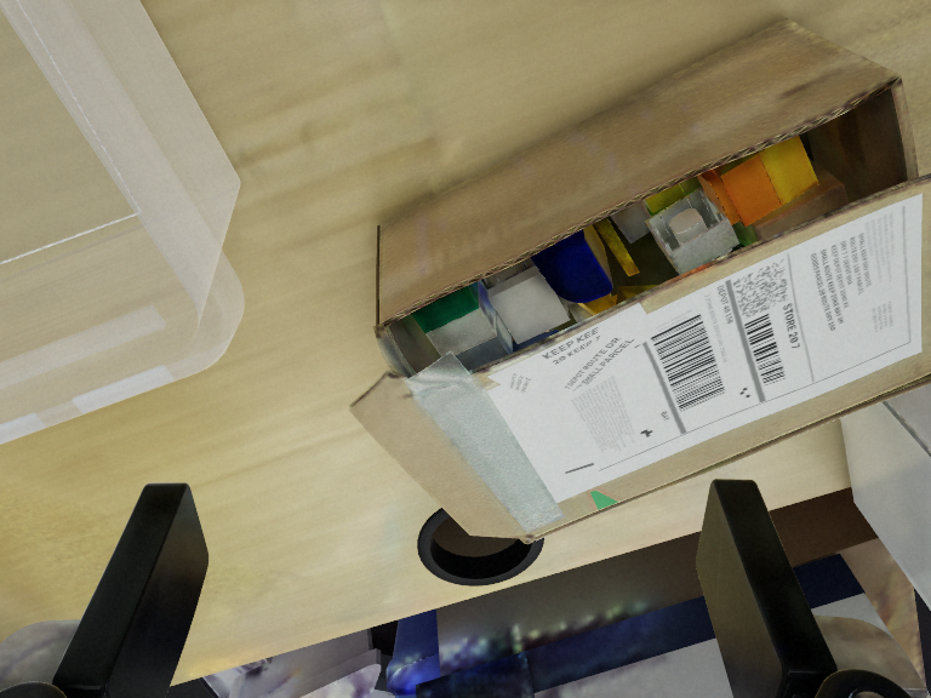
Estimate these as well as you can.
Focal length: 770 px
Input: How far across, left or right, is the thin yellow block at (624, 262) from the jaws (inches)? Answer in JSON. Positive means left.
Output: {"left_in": -3.3}
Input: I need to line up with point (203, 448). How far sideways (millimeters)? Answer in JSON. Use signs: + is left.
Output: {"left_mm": 168}
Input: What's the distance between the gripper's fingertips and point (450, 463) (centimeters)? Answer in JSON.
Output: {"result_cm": 21.5}
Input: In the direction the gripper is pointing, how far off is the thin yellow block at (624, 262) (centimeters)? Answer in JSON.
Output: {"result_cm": 24.7}
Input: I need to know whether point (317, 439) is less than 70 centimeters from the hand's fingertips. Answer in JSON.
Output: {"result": true}
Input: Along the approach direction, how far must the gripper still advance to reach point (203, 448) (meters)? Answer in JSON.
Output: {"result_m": 0.278}
